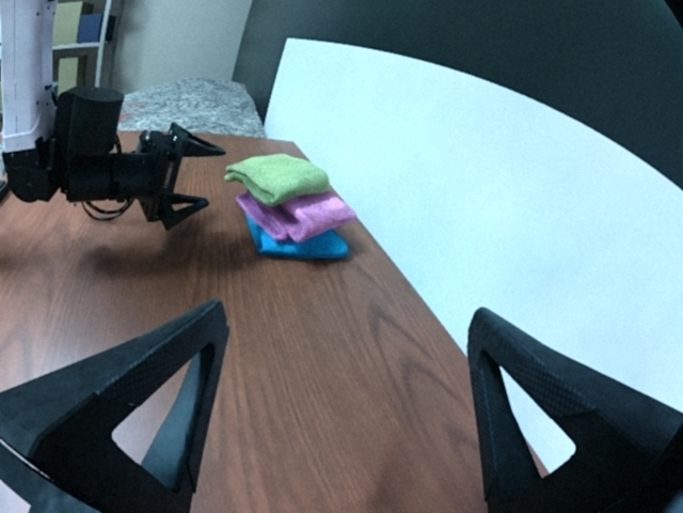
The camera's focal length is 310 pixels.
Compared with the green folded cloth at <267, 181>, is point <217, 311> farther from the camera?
No
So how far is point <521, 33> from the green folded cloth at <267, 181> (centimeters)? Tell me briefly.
Point <521, 33> and the green folded cloth at <267, 181> sit about 42.2 centimetres from each other.
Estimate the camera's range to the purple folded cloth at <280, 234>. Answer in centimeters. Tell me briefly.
The purple folded cloth at <280, 234> sits 44.8 centimetres from the camera.
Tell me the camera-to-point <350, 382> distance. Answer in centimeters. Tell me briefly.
From where the picture was taken, point <350, 382> is about 32.4 centimetres away.
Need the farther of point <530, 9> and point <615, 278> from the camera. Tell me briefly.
Looking at point <530, 9> and point <615, 278>, the one further back is point <530, 9>.
